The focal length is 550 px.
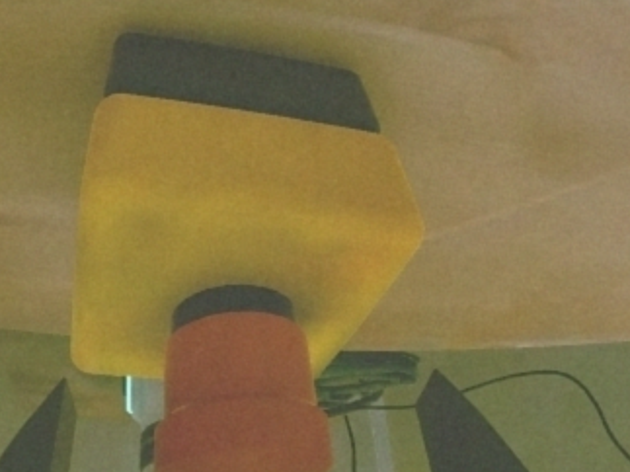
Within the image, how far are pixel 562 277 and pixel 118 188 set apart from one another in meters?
0.246

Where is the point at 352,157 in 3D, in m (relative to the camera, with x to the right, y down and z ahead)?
(0.009, -0.018, 0.124)

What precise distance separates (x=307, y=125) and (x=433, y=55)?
57 millimetres

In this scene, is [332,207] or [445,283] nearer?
[332,207]

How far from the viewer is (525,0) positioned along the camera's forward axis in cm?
14.7

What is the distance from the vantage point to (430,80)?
165 mm

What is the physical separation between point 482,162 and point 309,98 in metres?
0.088

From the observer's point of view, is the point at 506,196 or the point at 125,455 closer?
the point at 506,196

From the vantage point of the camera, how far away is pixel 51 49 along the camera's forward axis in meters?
0.134

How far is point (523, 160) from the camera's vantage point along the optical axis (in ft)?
0.655

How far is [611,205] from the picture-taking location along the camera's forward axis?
0.231 m

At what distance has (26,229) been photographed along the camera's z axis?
7.35 inches

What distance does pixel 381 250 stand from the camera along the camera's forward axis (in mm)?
117

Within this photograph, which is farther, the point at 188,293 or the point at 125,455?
the point at 125,455

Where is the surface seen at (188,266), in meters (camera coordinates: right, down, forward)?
(-0.026, 0.006, 0.110)

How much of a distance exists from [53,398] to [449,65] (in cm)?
14.2

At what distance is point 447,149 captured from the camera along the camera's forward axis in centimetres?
18.9

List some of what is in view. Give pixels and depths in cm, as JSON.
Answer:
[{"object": "emergency stop button", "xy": [274, 174], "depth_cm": 11.1}]
